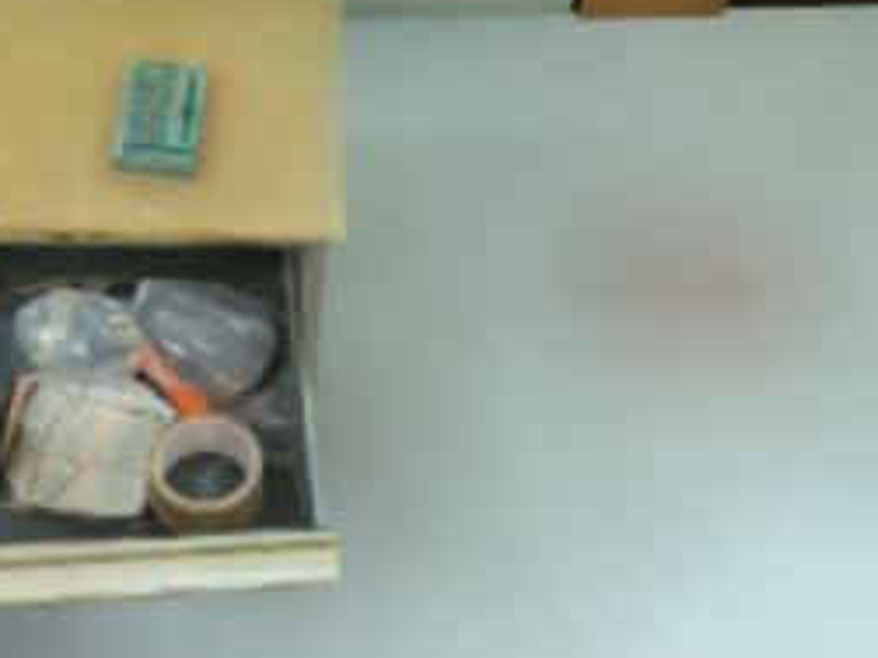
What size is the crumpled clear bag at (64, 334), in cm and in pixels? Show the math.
Real span ~ 10.8 cm
Edges: (14, 334), (139, 334)
Span in the image = 139 - 14 = 125 px
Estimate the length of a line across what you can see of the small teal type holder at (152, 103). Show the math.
Real span ~ 7.0 cm
Edges: (119, 112), (198, 124)
Span in the image = sqrt((198 - 119)**2 + (124 - 112)**2) = 80 px
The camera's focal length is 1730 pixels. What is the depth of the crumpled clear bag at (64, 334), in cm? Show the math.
Depth = focal length * real span / span in the image = 1730 * 10.8 / 125 = 149.5 cm
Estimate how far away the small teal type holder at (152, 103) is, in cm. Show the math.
Depth = focal length * real span / span in the image = 1730 * 7.0 / 80 = 151.4 cm
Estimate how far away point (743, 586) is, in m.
1.95
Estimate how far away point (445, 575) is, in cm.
193.2
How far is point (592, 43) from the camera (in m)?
2.48
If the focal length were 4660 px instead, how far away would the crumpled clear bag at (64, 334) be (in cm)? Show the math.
Depth = focal length * real span / span in the image = 4660 * 10.8 / 125 = 402.6 cm
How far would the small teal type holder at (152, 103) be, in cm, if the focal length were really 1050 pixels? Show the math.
Depth = focal length * real span / span in the image = 1050 * 7.0 / 80 = 91.9 cm
